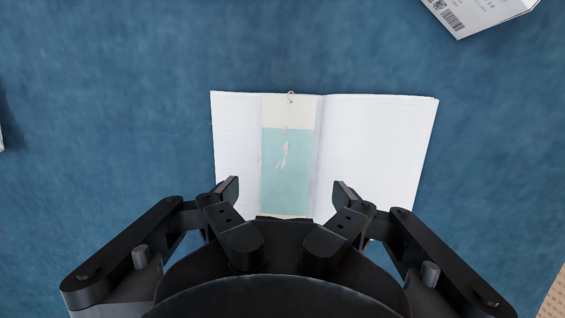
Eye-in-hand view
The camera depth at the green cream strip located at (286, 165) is 23.0 centimeters.
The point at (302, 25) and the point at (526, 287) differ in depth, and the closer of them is the point at (302, 25).
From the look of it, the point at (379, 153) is 21.9 centimeters from the camera.
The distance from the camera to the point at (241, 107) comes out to 22.0 centimeters.
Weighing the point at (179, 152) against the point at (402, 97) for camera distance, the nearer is the point at (402, 97).
